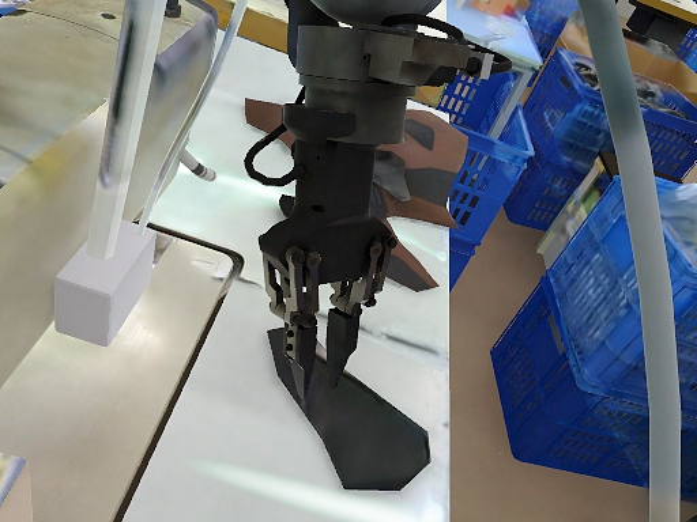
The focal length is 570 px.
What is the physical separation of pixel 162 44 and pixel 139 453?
25.6 centimetres

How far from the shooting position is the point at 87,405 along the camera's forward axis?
15.30 inches

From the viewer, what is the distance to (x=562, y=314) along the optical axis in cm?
137.8

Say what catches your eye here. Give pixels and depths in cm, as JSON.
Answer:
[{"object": "blue crate", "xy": [618, 333], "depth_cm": 117.9}]

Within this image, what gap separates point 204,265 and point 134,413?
0.539 ft

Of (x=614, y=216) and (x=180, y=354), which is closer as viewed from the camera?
(x=180, y=354)

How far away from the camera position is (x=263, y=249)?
0.355 meters

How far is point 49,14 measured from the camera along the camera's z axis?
296mm

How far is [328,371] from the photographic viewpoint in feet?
1.380

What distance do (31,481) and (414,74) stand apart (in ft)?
1.056

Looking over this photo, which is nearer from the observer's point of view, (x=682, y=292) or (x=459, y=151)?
(x=459, y=151)

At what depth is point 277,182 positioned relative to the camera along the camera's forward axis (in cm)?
33.0

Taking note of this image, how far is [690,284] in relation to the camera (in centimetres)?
104.1

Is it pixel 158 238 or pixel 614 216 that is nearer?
pixel 158 238

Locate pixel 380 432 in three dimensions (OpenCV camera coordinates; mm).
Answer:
(25, 133, 442)

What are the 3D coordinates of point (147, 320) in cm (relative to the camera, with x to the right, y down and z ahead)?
(-16.1, 4.7, 45.7)

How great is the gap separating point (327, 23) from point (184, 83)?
0.098 meters

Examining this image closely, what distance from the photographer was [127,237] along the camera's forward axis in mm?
291
